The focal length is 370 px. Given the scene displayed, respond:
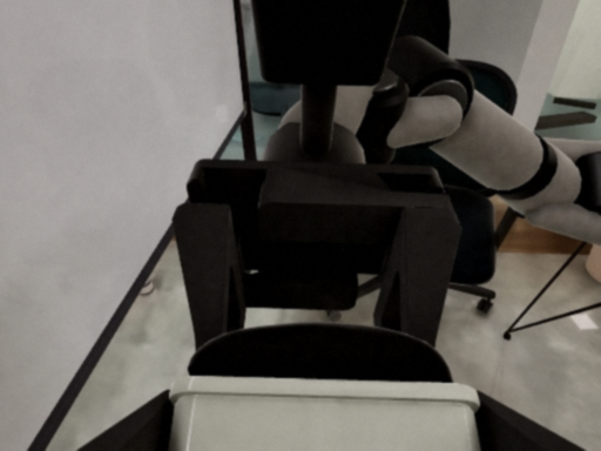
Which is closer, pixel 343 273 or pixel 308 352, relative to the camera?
pixel 308 352

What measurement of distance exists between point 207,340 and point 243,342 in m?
0.042

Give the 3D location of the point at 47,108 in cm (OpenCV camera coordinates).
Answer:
(-22.0, -10.2, 31.9)

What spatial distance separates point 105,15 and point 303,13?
40.1cm

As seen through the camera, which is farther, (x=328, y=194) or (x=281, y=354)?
(x=328, y=194)

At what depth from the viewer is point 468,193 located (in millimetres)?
1354

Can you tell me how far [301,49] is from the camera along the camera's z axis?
0.111m

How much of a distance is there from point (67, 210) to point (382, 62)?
1.120 ft

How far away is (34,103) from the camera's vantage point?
0.305 metres

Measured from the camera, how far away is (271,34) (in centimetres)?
10.5

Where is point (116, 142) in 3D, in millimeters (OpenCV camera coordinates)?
(-213, -96, 424)

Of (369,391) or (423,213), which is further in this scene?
(423,213)

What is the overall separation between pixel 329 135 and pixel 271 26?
0.059 metres

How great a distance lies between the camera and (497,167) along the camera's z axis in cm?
30.9

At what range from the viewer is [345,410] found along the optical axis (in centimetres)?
6.1

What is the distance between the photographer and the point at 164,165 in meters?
0.549

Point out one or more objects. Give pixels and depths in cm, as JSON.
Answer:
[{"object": "dark metal board stand", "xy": [248, 138], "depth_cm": 110.7}]

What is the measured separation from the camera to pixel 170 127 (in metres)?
0.565
